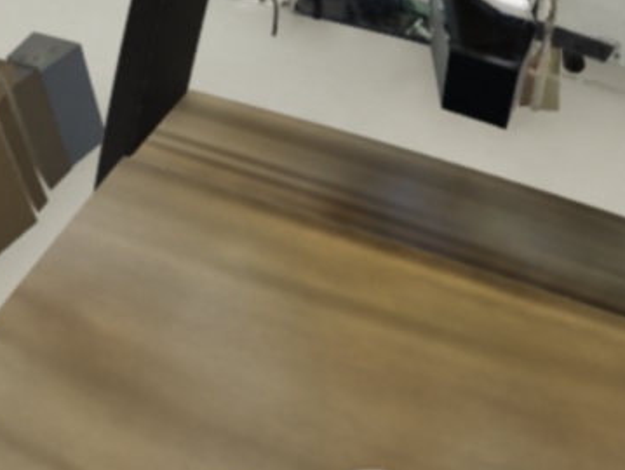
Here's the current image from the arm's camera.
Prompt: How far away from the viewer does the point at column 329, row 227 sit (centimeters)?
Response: About 21.5 centimeters

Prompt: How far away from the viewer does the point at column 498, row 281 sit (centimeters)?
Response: About 20.0 centimeters

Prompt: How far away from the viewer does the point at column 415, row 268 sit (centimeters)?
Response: About 20.3 centimeters

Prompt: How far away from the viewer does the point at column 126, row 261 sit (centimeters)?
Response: About 20.7 centimeters

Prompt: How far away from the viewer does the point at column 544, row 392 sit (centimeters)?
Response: About 17.5 centimeters

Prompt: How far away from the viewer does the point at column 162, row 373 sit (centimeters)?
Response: About 18.2 centimeters

